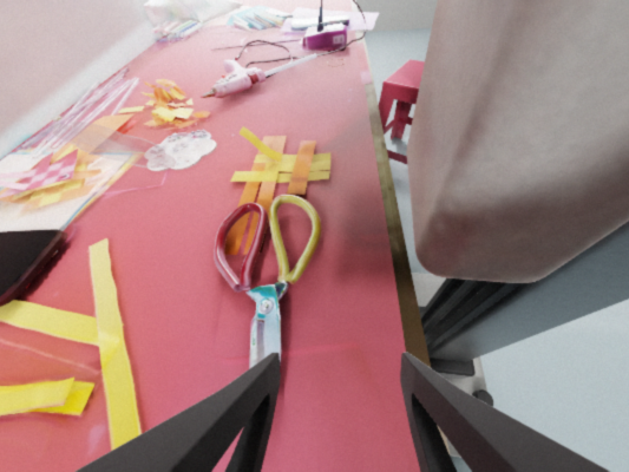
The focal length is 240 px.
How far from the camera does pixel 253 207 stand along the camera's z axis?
0.879ft

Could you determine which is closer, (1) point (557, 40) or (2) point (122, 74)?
(1) point (557, 40)

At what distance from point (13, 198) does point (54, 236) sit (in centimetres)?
12.3

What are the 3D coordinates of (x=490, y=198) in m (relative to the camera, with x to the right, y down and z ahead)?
(0.081, -0.017, 0.098)

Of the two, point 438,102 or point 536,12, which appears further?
point 438,102

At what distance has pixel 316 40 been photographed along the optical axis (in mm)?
569

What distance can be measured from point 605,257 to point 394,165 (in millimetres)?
1334

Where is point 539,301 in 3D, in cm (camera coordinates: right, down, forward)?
(25.1, 7.2, 23.2)

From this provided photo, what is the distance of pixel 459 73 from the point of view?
0.338 feet

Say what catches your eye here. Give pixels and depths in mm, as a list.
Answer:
- long yellow paper strip (120, 425): 181 mm
- scissors (269, 294): 206 mm

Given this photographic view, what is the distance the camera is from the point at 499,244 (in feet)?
0.394

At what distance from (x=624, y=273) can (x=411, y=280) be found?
0.175 metres

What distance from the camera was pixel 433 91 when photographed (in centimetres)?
14.7

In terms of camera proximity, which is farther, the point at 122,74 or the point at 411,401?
the point at 122,74

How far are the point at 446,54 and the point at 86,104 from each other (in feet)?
2.098

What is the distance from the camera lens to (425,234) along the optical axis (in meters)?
0.150

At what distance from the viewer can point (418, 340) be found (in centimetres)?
18.0

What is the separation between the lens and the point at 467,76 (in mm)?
93
